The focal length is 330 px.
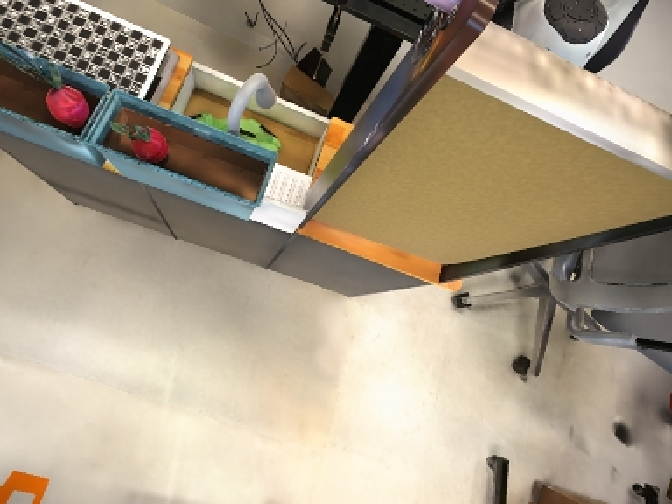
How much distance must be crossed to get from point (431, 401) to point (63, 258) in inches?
55.77

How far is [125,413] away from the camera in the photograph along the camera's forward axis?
972mm

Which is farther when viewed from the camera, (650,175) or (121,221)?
(121,221)

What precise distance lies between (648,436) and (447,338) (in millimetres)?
1062

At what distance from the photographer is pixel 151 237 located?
109.2cm

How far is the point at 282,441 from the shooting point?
3.660ft

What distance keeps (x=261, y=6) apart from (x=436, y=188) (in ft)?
4.67

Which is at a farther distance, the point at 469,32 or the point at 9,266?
the point at 9,266

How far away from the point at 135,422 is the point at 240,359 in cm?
37.1

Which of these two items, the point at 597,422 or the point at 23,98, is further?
the point at 597,422

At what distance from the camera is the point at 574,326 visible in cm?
104.1

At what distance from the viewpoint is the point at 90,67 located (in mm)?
560

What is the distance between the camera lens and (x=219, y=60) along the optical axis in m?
1.30

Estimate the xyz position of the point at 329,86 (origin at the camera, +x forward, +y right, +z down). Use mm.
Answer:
(1450, -38, -725)

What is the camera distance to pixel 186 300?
1094 mm

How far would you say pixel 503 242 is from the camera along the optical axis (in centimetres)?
56.1

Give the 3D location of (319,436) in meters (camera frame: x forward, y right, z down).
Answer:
(1.160, -0.067, 0.650)
